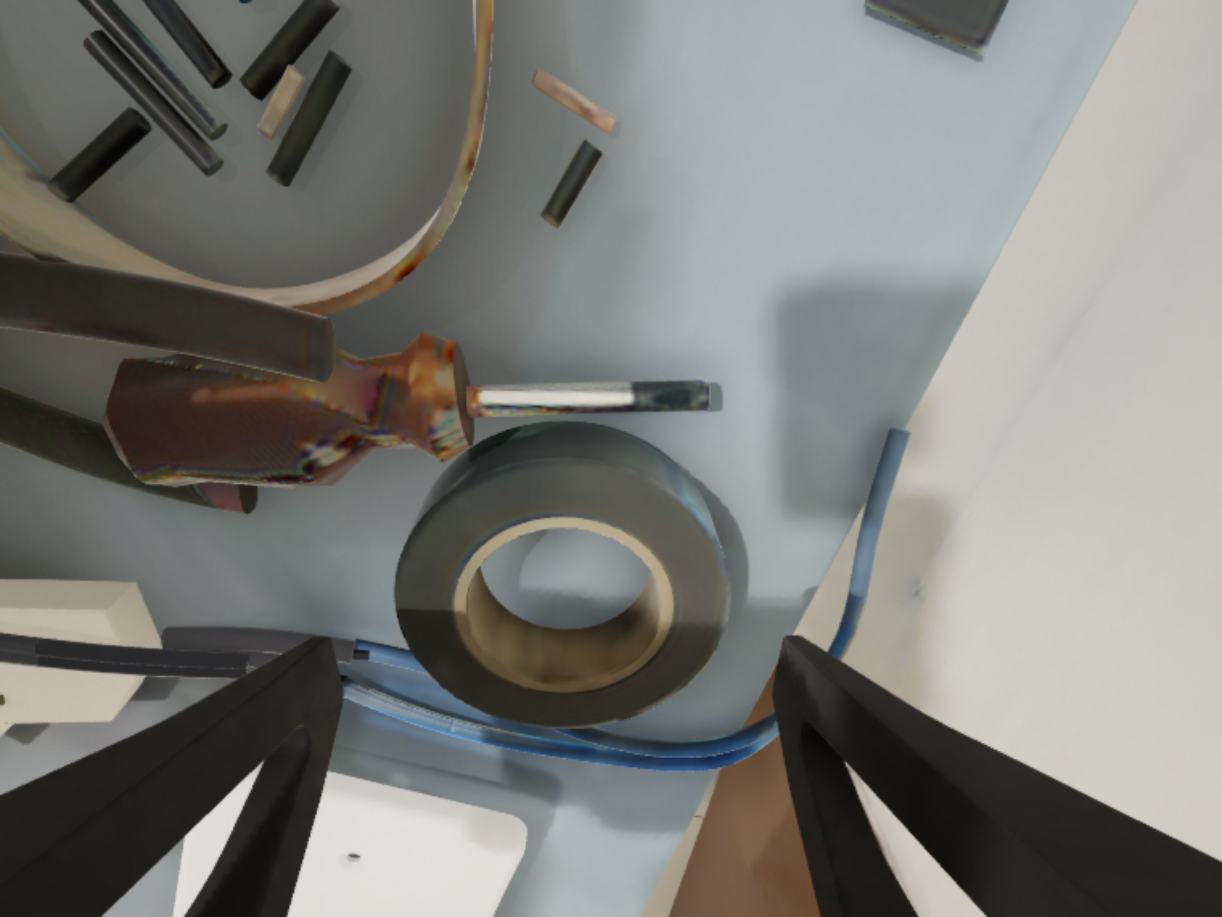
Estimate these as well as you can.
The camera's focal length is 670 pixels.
| required jaw opening for the black insulating tape roll located at (492, 655) | 63 mm. |
| camera proximity the black pliers vs the black insulating tape roll located at (492, 655) | The black pliers. |
